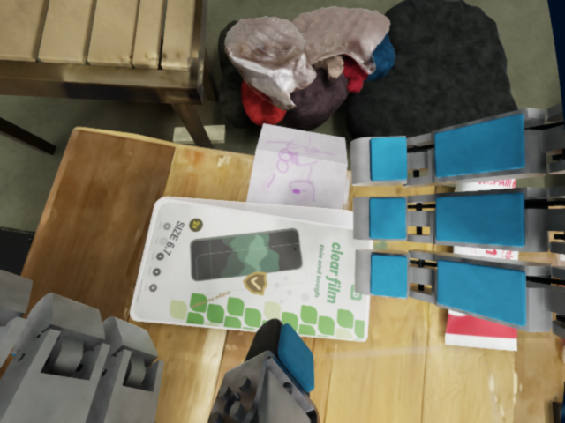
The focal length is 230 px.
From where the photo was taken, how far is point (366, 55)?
2.614 ft

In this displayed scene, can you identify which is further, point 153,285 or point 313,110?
point 313,110

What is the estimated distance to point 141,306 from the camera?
169 millimetres

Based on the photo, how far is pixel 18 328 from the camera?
0.084 meters

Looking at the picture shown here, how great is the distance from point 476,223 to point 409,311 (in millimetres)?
118

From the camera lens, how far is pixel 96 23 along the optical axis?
41.3cm

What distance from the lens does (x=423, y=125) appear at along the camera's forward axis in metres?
0.897

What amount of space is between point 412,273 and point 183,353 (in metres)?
0.168

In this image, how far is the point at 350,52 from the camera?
784mm

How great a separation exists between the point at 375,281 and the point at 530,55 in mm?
1866

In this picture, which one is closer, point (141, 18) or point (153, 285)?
point (153, 285)

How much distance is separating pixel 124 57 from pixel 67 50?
0.093 m

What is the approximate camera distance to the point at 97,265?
0.178 meters

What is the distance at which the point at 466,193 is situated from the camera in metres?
0.109

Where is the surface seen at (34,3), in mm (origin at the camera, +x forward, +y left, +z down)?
(410, 436, -368)

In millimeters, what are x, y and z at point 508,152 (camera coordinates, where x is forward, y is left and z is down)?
(96, -93, -25)

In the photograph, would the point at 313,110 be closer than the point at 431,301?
No
